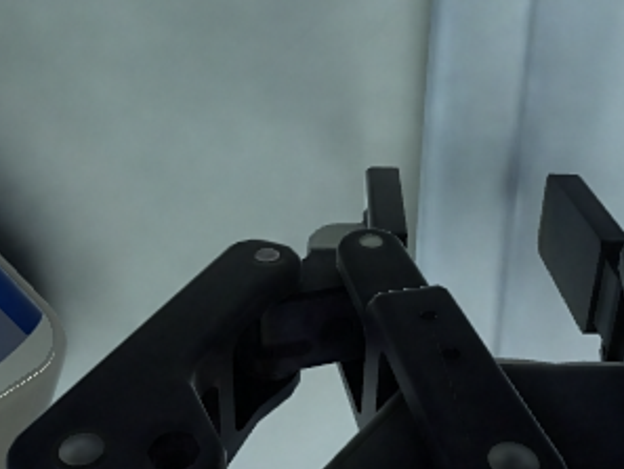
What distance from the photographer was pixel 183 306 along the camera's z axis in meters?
0.108

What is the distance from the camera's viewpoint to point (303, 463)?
24.6cm

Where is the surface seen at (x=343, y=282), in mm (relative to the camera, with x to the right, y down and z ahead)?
(6, 8, 124)

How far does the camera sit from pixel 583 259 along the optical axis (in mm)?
143

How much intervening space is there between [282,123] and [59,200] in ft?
0.230

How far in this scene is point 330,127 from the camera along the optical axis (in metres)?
0.194

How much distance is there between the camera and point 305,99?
0.628ft

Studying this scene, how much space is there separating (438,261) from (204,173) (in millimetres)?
71

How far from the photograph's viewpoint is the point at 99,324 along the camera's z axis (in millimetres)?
227

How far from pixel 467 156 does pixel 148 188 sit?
0.092 m

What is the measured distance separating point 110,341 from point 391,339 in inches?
6.04

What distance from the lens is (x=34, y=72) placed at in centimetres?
19.3

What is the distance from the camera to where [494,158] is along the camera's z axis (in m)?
0.184

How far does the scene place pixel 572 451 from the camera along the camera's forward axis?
0.280ft

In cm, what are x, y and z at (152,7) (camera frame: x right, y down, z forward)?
(-4.2, -6.0, 18.3)

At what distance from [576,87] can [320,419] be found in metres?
0.133

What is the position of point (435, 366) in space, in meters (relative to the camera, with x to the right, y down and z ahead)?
(0.016, 0.016, 0.089)
